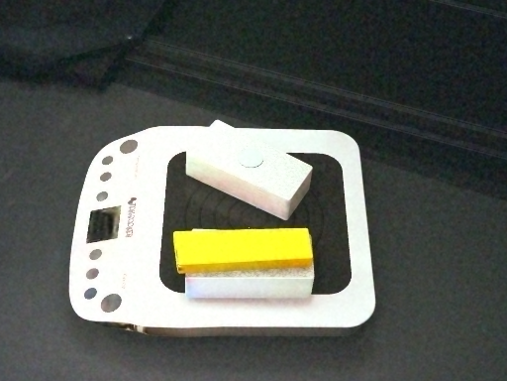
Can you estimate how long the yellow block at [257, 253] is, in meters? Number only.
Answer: 0.076
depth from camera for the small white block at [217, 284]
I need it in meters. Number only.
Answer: 0.494
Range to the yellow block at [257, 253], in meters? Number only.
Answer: 0.490
